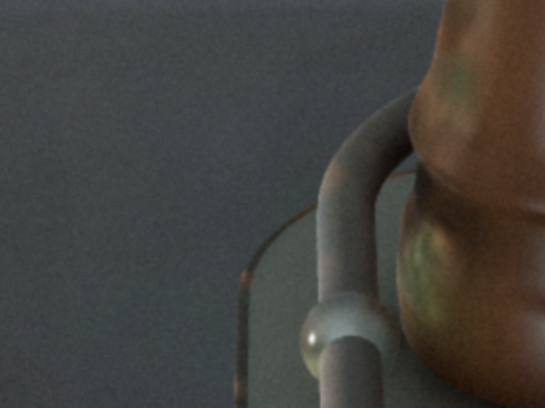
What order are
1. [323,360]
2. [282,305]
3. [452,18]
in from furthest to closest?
[282,305] → [452,18] → [323,360]

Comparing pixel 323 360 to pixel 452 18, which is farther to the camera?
pixel 452 18

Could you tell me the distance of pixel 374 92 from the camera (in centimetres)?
144.7

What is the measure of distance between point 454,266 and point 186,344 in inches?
35.64

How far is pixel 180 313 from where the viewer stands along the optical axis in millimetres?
1501

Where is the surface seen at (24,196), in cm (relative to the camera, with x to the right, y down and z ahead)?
(-10.5, -0.3, 147.5)

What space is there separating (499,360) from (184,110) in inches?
33.67

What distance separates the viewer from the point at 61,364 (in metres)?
1.51

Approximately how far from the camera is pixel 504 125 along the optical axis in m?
0.59

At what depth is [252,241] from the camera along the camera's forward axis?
148.3 cm

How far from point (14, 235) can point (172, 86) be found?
0.10 meters

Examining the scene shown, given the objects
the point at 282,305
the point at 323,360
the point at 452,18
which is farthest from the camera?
the point at 282,305

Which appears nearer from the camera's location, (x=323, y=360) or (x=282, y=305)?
(x=323, y=360)

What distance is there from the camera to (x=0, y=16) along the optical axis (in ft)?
4.71

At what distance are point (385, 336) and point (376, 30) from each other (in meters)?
0.87

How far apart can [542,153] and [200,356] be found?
0.93 metres

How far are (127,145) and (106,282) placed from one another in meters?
0.07

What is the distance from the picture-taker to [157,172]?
1.47 meters

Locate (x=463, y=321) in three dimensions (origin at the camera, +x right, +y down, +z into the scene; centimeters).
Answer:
(3.3, 2.0, 60.6)

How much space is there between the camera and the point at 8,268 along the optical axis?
1.49 m

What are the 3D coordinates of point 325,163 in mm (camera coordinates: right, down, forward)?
(22, -17, 1464)

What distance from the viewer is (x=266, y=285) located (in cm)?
65.0
